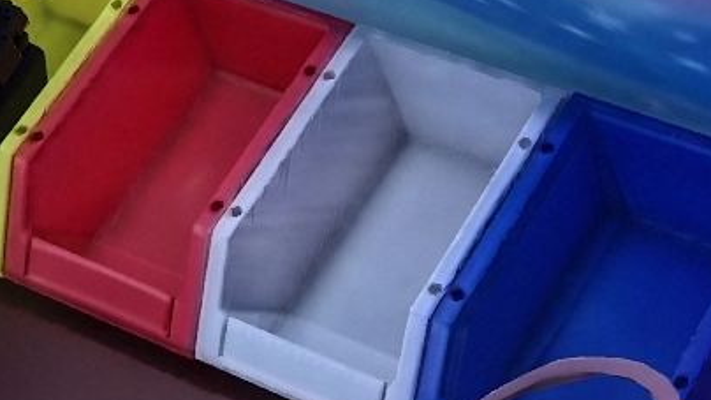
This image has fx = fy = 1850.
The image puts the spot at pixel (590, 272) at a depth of 91 cm.
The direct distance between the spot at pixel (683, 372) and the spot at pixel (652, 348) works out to 10 cm.
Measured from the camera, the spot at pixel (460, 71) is 90 cm away.
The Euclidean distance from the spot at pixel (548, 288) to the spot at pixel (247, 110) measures 21 cm.
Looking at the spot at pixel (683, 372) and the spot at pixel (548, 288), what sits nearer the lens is the spot at pixel (683, 372).
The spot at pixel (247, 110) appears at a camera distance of 101 cm.
